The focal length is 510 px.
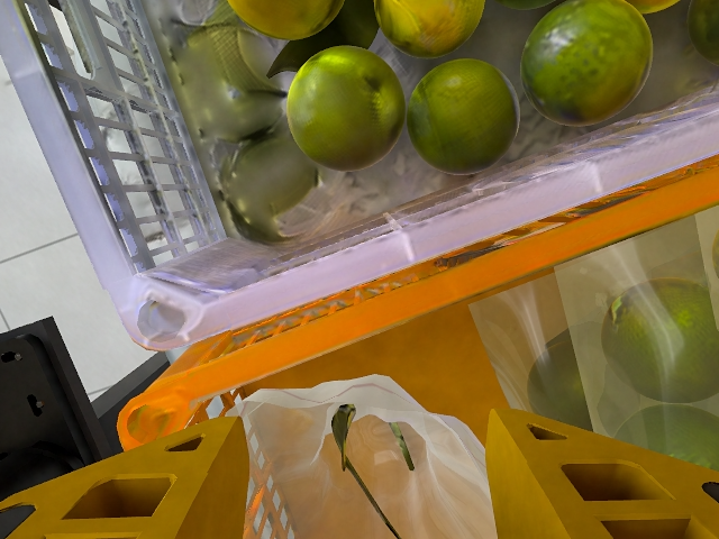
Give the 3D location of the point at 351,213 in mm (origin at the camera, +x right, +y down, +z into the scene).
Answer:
(-5, -33, 303)

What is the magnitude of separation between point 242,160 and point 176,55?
67mm

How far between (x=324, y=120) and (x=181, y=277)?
99 mm

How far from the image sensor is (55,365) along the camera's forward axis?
0.33 metres

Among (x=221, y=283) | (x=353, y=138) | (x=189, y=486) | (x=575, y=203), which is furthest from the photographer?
(x=353, y=138)

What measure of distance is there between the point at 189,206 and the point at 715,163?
25.7 centimetres

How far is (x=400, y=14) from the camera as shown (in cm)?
24.2

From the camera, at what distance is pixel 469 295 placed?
0.19 meters

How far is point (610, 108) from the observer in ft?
0.82

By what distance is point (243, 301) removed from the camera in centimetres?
18.2

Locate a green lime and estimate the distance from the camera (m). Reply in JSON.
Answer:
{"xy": [369, 104], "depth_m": 0.236}

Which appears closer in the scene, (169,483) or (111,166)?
(169,483)

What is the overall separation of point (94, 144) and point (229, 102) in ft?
0.37

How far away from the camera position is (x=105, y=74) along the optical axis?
218 mm

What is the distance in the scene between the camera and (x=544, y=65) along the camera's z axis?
24.7 centimetres

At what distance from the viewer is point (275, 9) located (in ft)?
0.77

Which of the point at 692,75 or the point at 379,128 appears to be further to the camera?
the point at 692,75

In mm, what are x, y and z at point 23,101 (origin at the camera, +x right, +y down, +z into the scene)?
(-112, -56, 169)
